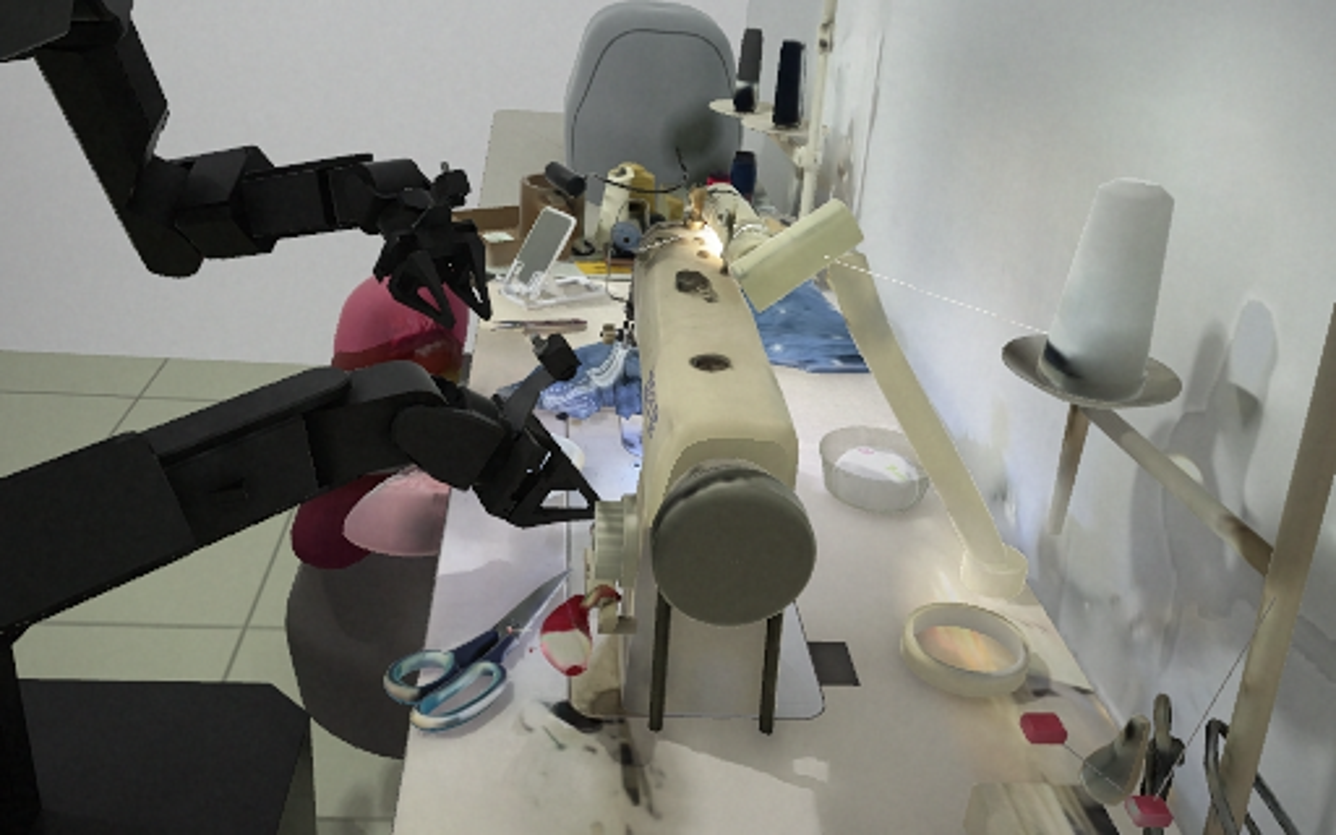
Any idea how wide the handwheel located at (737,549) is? Roughly 100 mm.
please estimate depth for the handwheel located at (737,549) Roughly 699 mm.
